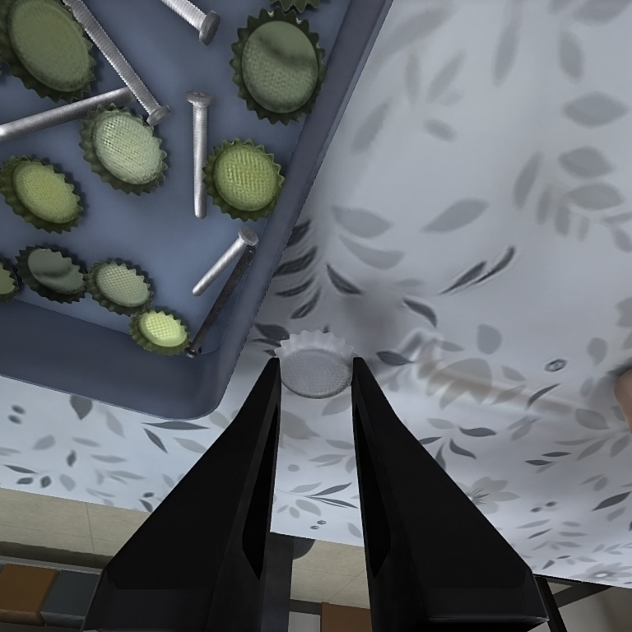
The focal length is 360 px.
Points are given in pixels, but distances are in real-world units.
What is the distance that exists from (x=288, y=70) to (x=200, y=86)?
3.2 centimetres

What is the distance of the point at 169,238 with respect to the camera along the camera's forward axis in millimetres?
163

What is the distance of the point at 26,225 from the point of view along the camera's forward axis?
16.1 cm

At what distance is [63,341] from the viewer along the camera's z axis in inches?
7.22

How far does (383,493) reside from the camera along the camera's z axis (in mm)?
79

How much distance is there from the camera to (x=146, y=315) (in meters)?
0.188

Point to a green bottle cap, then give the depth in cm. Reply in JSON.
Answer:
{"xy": [36, 197], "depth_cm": 15.2}

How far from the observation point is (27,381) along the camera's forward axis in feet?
0.547

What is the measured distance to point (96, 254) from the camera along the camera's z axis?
0.169 meters

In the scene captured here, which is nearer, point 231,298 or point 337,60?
point 337,60

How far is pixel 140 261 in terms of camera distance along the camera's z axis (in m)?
0.171

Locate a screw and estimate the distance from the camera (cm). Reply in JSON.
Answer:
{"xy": [199, 129], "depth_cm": 12.9}

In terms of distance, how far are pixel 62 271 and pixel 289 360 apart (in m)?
0.129

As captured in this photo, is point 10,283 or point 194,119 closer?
point 194,119

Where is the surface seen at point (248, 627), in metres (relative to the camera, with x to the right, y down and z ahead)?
(-0.016, 0.073, 0.084)

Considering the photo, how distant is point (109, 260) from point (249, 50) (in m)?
0.111

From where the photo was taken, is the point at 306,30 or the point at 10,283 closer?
the point at 306,30

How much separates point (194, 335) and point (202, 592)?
0.155 meters

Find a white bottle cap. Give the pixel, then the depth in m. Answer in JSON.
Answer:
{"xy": [322, 358], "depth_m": 0.123}

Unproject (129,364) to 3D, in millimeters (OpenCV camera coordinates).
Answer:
(-98, 26, 189)
